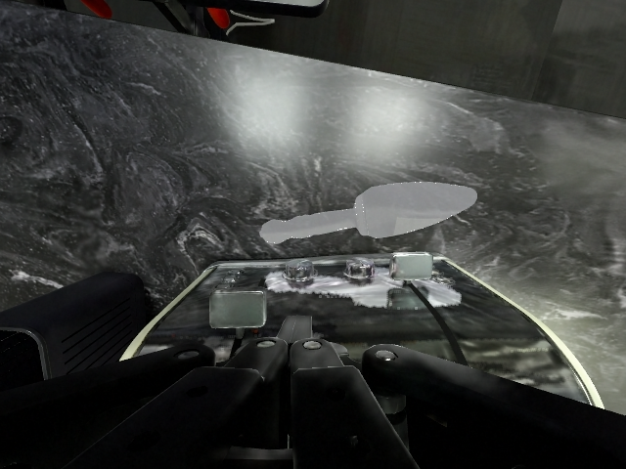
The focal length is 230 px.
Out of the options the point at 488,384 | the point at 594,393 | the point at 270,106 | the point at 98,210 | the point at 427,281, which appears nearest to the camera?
the point at 488,384

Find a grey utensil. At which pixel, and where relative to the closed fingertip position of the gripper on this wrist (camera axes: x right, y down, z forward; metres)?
(405, 217), offset (0.109, -0.066, 0.149)

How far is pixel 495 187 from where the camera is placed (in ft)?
0.832

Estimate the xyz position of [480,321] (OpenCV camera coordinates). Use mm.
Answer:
(104, 54, 143)

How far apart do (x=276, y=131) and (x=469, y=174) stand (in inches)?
8.40

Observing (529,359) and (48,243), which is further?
(48,243)

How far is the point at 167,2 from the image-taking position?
0.272 m

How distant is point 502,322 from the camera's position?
14.2cm

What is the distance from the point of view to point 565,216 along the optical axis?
261 millimetres

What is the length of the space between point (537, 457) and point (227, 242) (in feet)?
0.876

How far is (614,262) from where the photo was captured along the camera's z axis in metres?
0.272

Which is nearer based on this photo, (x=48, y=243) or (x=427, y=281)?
(x=427, y=281)

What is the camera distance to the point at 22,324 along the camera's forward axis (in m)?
0.167

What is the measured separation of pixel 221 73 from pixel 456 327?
0.296m

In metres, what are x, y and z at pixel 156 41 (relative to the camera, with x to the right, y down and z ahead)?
(-0.153, -0.188, 0.224)

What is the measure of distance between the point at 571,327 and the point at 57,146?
63.4 centimetres

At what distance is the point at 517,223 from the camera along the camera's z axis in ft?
0.859

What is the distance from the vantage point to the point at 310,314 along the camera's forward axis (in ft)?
0.503
